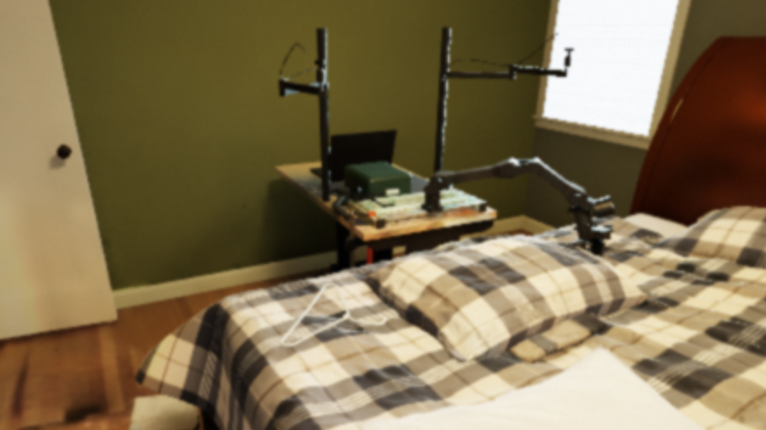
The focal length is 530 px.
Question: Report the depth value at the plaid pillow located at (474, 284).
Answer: 1.48 metres from the camera.

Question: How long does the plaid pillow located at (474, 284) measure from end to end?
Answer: Roughly 0.66 metres at its longest.

